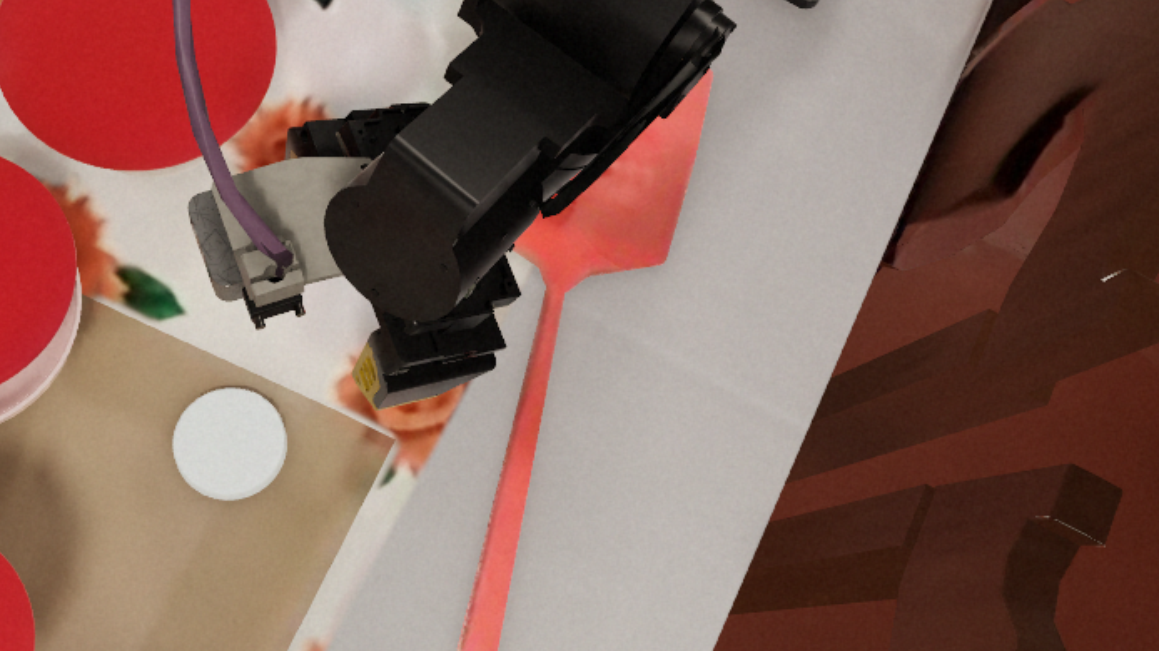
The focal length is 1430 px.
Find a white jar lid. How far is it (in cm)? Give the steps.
Pixel: (222, 431)
Opposite edges: (172, 444), (286, 444)
Size in the image = 286 - 172 = 114 px
True size ≈ 5.7 cm
Depth = focal length · true size / size in the image = 1430 · 5.7 / 114 = 71.5 cm
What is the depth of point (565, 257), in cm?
79.9
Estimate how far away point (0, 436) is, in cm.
72.0
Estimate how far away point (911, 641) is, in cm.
57.3
